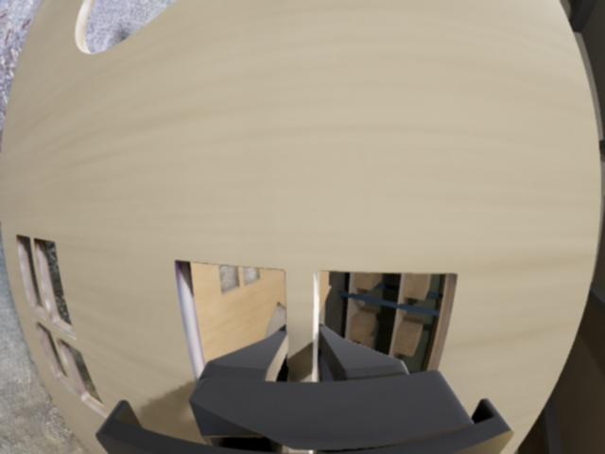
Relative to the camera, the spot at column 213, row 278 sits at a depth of 22.2 inches.
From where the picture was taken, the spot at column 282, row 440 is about 1.7 inches away.
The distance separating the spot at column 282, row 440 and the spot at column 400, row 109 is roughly 4.5 inches.
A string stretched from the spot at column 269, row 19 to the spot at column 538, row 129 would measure 5.4 inches.
